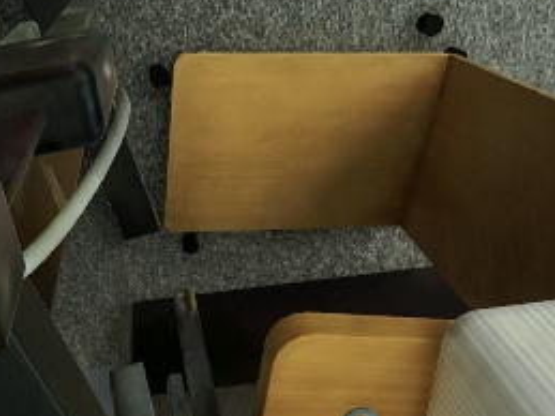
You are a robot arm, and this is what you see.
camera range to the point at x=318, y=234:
1072 mm
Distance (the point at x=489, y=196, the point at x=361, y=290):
334 mm
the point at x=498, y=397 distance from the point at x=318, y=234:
821 mm
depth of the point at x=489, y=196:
834 mm
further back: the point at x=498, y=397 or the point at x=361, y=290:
the point at x=361, y=290
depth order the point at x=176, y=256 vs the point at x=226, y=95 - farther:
the point at x=176, y=256
